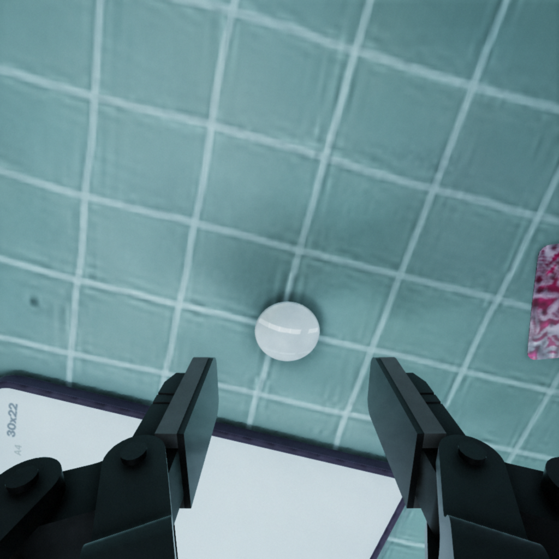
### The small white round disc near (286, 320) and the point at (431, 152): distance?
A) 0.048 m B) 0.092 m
B

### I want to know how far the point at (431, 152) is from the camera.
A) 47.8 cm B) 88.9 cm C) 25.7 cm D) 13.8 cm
D

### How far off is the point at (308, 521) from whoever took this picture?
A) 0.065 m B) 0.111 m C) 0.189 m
C

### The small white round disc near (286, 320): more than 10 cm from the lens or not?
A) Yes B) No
A

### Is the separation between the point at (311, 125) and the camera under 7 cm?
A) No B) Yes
A

